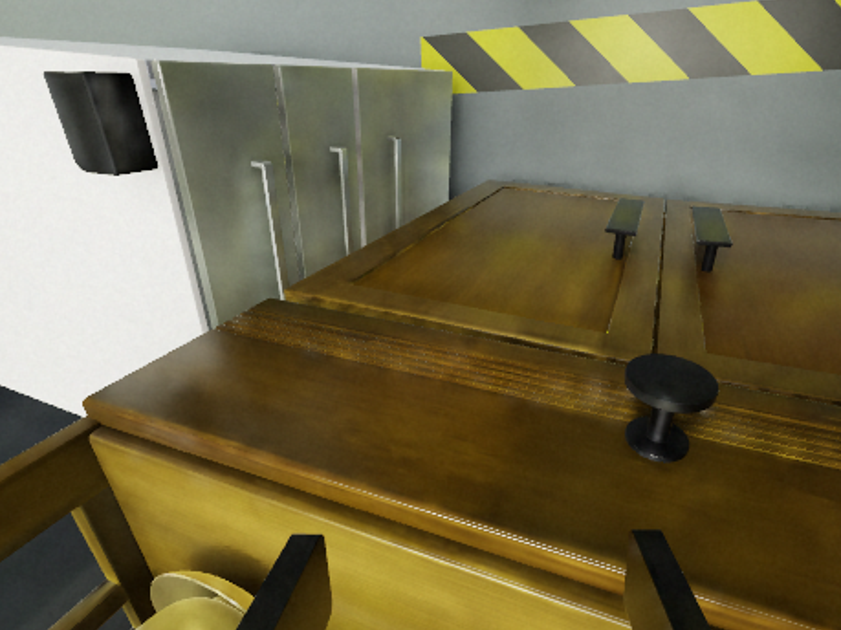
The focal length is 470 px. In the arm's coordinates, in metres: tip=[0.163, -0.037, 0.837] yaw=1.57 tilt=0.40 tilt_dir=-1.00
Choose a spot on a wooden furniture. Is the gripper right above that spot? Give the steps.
Wooden furniture: at (570, 460)
Where the gripper would land: (647, 144)
Error right in the image ≈ 0.007 m (as if seen from straight overhead; perspective puts the point's pixel left of the landing spot)
Error up in the image ≈ -0.072 m
Image right, in the arm's axes = (cos(yaw), sin(yaw)) = (cos(1.57), sin(1.57)) = (0.001, 1.000)
Image up, in the arm's axes = (-sin(yaw), cos(yaw)) = (-1.000, 0.001)
Move = error right × image right + error up × image up = 0.007 × (0.001, 1.000) + (-0.072) × (-1.000, 0.001) = (0.072, 0.007) m
Target = tip + move = (0.163, -0.037) + (0.072, 0.007) = (0.235, -0.030) m
Distance to move = √(0.072² + 0.007²) = 0.072 m
Lined up (within 0.02 m)? 0.072 ≥ 0.02, so no
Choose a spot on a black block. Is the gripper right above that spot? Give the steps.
Black block: at (116, 116)
Where the gripper would land: (647, 144)
Error right in the image ≈ -0.359 m
Error up in the image ≈ 0.078 m
Image right, in the arm's axes = (cos(yaw), sin(yaw)) = (cos(1.57), sin(1.57)) = (0.001, 1.000)
Image up, in the arm's axes = (-sin(yaw), cos(yaw)) = (-1.000, 0.001)
Move = error right × image right + error up × image up = -0.359 × (0.001, 1.000) + 0.078 × (-1.000, 0.001) = (-0.078, -0.359) m
Target = tip + move = (0.163, -0.037) + (-0.078, -0.359) = (0.085, -0.396) m
Distance to move = √((-0.078)² + (-0.359)²) = 0.367 m
Lined up (within 0.02 m)? 0.367 ≥ 0.02, so no
